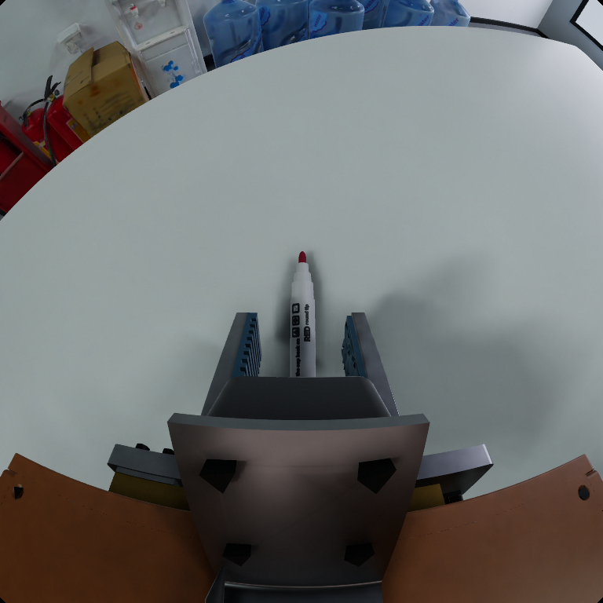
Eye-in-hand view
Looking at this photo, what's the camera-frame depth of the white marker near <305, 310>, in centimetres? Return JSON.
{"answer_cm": 14.2}
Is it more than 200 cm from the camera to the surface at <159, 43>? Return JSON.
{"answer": false}
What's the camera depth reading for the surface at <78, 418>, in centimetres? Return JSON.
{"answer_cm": 13.9}
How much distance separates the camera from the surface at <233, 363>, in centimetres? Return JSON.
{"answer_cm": 9.5}
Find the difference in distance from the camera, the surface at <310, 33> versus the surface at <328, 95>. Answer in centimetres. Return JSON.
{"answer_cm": 83.1}
